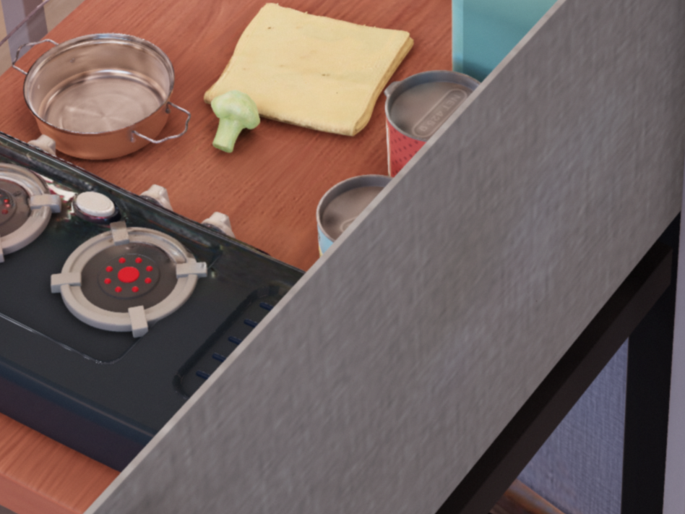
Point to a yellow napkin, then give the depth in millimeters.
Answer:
[278, 44], 1791 millimeters

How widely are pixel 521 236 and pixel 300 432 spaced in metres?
0.233

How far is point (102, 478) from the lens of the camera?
153.9 centimetres

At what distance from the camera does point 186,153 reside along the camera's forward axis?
5.683ft

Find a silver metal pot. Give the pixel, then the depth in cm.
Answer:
[103,96], 177.2 cm

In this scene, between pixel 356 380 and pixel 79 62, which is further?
pixel 79 62

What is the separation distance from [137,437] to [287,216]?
0.772ft

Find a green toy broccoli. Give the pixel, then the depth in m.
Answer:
(230, 111), 1.717 m

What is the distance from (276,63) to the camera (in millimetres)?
1776

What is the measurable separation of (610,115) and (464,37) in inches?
4.05

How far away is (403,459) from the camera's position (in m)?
1.562

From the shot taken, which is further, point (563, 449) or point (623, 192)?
point (563, 449)

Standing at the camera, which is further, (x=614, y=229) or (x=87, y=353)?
(x=614, y=229)

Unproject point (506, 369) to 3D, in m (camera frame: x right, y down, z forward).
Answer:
(0.101, 0.069, 1.648)

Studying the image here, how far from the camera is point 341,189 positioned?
1.625m

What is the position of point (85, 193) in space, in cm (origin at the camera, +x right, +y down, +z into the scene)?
(-15.8, -3.9, 163.8)

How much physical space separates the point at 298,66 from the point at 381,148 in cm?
9.2

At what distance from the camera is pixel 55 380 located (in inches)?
60.34

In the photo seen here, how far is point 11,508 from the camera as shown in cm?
156.6

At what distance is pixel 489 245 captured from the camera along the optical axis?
1.552 meters
